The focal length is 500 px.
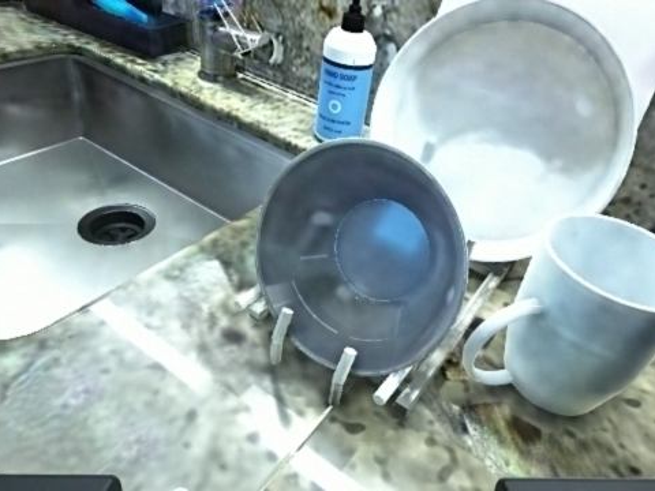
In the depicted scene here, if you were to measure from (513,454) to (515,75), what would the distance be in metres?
0.297

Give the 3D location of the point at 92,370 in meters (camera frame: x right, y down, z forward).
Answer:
(-0.149, 0.079, 0.325)

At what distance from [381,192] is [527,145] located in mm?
165

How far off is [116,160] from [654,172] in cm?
74.2

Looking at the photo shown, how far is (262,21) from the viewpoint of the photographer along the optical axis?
706 mm

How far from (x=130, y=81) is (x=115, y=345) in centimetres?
51.6

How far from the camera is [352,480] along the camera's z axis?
28.6cm

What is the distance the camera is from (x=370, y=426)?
31.5 cm

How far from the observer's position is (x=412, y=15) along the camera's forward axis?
1.892ft

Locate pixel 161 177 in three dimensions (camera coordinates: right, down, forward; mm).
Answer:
(-252, -103, 778)

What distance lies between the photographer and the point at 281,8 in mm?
678

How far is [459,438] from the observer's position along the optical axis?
315 millimetres

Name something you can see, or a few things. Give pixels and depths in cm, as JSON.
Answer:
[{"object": "blue soap bottle", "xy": [347, 119], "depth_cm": 59.3}, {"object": "white mug", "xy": [631, 276], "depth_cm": 33.5}, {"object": "dish", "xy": [363, 277], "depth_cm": 35.3}]

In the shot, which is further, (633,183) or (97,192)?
(97,192)

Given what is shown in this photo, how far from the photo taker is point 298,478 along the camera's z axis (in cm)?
28.4

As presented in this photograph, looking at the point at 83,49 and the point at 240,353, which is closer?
the point at 240,353

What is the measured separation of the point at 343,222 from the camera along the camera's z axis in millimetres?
357
